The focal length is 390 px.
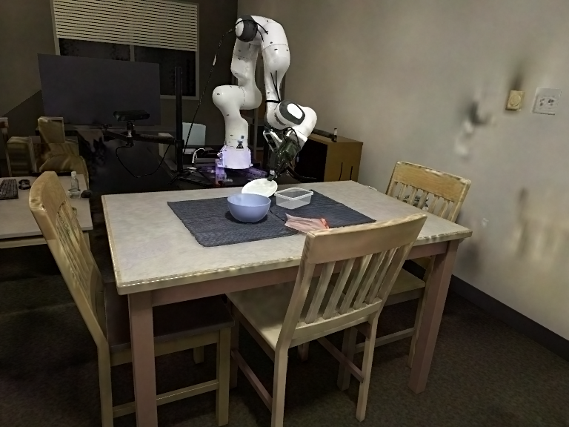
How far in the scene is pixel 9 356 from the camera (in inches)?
66.55

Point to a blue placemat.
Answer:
[209,223]

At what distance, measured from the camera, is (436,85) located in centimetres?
254.3

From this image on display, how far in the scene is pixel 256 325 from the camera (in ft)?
4.211

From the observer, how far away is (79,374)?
1.621m

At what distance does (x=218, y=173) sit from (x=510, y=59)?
65.92 inches

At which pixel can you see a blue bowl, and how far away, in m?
[247,204], 1.401 m

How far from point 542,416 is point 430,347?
0.543 m

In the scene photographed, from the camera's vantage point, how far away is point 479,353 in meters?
1.938

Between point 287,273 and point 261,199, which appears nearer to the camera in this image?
point 287,273

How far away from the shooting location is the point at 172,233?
1.193 meters

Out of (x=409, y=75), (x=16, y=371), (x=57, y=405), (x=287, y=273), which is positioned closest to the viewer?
(x=287, y=273)

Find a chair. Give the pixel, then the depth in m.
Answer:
[115,306], 1.326 m

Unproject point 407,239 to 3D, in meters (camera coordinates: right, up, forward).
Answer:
(0.363, -0.076, 1.143)

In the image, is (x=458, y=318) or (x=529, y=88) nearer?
(x=529, y=88)

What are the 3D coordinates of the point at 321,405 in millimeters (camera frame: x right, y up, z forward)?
(147, -773, 1554)

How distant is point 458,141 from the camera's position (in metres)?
2.420

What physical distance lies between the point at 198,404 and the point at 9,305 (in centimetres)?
126.2

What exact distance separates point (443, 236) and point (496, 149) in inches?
45.26

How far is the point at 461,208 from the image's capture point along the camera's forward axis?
2.434 metres

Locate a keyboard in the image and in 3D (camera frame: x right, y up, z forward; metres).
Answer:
[6, 188], at (-1.787, 0.159, 2.483)
